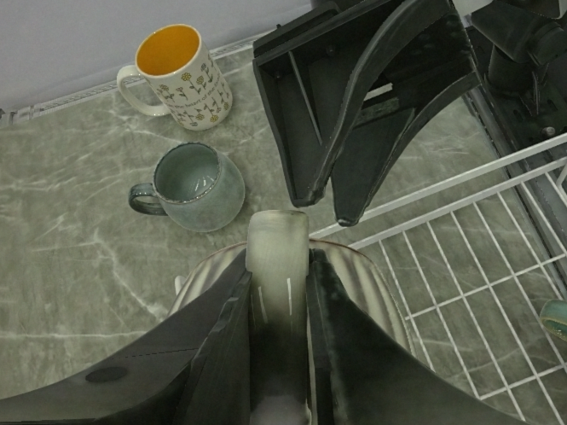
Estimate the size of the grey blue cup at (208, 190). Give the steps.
Physical size: about 10.7 cm
Edge pixels: (153, 171), (242, 202)
Size in pixels = sqrt((242 - 153)^2 + (202 - 171)^2) = 94 px
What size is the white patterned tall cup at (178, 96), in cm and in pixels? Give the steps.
Physical size: about 13.2 cm
Edge pixels: (146, 38), (197, 130)
Size in pixels = sqrt((197 - 146)^2 + (130 - 38)^2) = 105 px
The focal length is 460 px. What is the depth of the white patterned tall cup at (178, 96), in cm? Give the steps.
Depth = focal length * physical size / size in pixels = 460 * 13.2 / 105 = 57.8 cm
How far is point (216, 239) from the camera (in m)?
0.568
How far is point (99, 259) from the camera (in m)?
0.586
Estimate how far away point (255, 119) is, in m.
0.644
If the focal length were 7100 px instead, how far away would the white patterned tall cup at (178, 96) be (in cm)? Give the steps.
Depth = focal length * physical size / size in pixels = 7100 * 13.2 / 105 = 892.6 cm
